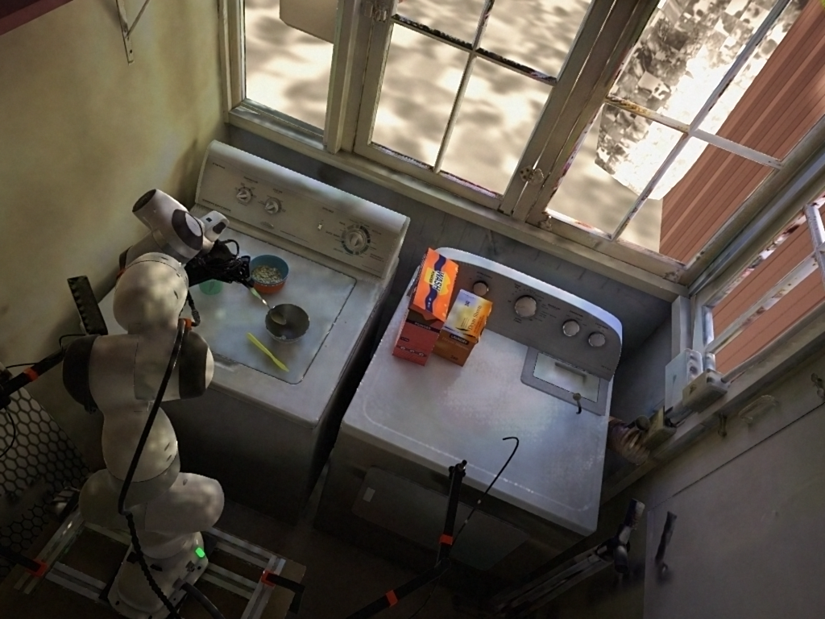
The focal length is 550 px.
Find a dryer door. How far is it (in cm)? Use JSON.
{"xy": [417, 517], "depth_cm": 171.0}
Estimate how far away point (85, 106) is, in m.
1.270
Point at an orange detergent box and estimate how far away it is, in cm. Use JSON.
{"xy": [415, 342], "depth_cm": 155.6}
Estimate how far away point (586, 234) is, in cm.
182.3
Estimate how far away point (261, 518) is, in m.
2.135
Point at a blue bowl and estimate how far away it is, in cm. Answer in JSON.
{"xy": [273, 262], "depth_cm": 169.2}
